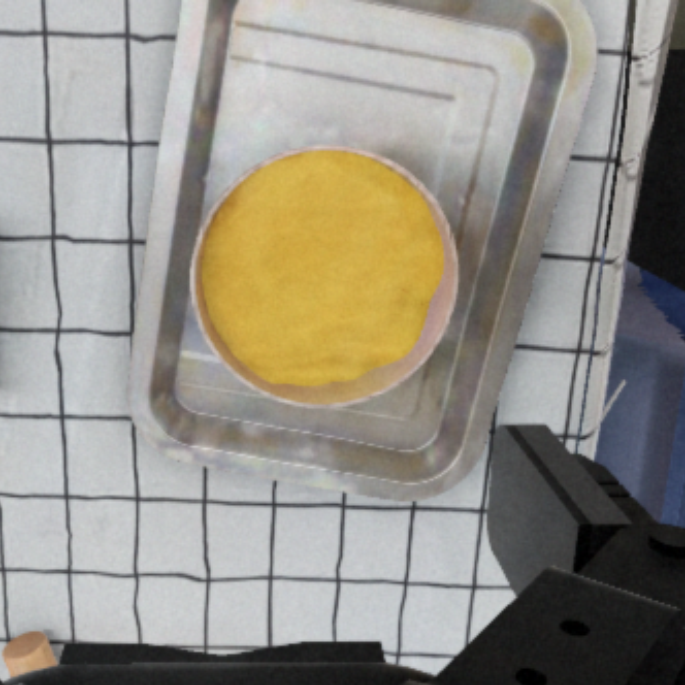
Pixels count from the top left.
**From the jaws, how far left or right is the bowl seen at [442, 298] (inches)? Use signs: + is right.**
4

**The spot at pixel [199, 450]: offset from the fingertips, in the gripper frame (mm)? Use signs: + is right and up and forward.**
[-19, -119, 287]

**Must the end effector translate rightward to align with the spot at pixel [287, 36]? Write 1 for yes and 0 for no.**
1

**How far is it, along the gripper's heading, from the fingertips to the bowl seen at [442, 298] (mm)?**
254

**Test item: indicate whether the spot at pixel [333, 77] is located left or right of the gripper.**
right

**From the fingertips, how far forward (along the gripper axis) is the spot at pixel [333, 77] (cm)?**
30

